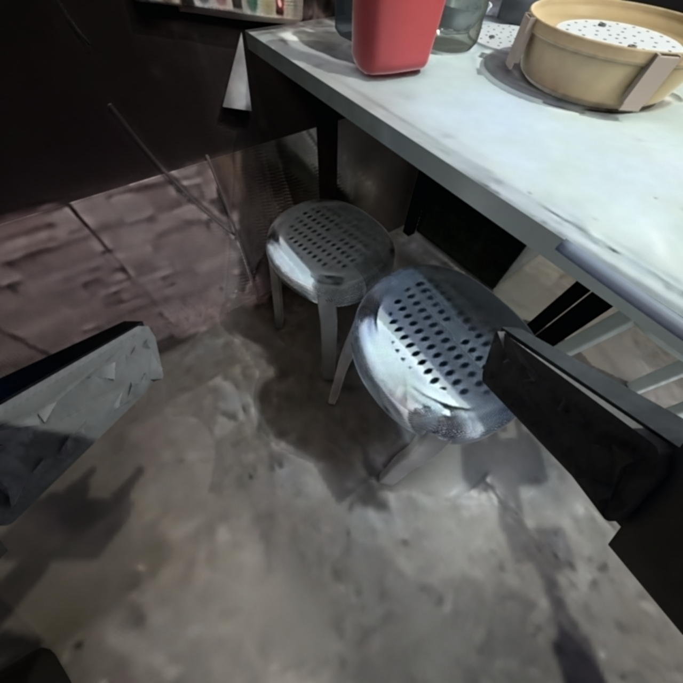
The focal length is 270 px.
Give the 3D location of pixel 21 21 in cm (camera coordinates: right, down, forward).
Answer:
(-45.6, -45.7, 38.9)

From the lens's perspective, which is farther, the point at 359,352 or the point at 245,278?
the point at 245,278

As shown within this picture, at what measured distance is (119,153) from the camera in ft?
1.806

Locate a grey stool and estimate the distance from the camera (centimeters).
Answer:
[306,236], 66.4 centimeters

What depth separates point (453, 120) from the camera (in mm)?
368

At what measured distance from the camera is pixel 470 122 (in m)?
0.366

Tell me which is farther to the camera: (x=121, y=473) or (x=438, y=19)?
(x=121, y=473)

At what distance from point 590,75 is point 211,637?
1.237 metres

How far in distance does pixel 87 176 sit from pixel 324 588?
105.5 cm

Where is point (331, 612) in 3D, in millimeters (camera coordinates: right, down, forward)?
(-24, 645, 650)

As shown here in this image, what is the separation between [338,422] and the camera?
0.867 meters

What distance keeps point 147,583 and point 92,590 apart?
0.415 ft

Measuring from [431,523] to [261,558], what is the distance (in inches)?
17.97

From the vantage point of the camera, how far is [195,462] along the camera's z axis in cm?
79.8

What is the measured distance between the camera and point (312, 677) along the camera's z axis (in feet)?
1.962

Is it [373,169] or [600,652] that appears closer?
[600,652]

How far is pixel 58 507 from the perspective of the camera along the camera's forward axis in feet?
2.416

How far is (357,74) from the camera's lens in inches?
17.07
